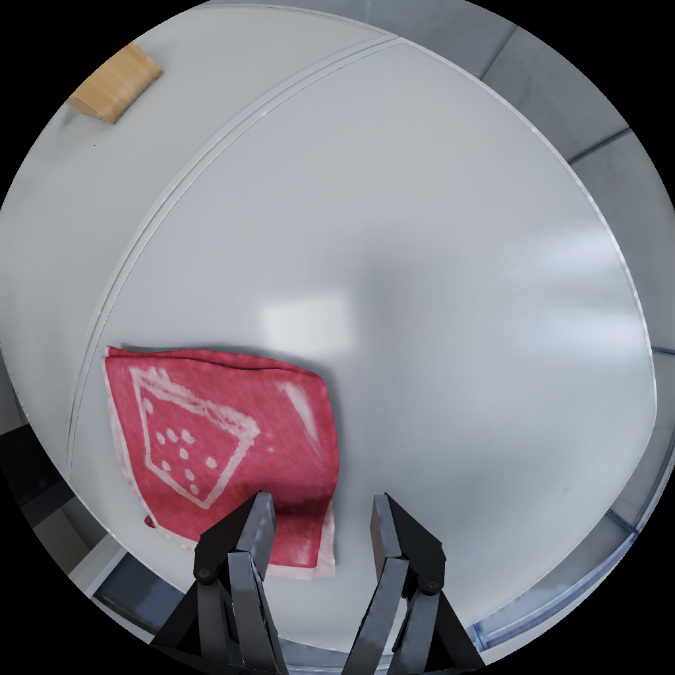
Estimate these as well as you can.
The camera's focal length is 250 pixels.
Could you tell me how far apart the red cloth seen at (209, 426) and the spot at (312, 239) really are (cm)? Roughly is fine. Don't use digits.
=> ten centimetres
What is the depth value of the spot at (139, 205) (cm)? Roughly is fine. Don't use digits.
=> eleven centimetres
Quick one: depth of the spot at (135, 383) (cm)? Roughly is fine. Don't use digits.
=> ten centimetres
How much is the distance from the spot at (58, 366) to the spot at (360, 153) (cm)? Roughly is fine. Don't use digits.
=> thirty centimetres
Less than 20 centimetres between the lens and the spot at (360, 153)?
=> yep
Distance between the spot at (135, 383) and the spot at (139, 205) please
Measure in cm. Roughly is fine. Don't use digits.
=> twelve centimetres
How far do you reckon the spot at (418, 283) is from the spot at (488, 541) (cm)? Roughly is fine. Don't use digits.
=> twenty-two centimetres
How far is the spot at (312, 239) from me, looking through this camera (cm)? Roughly is fine. Don't use digits.
=> eleven centimetres
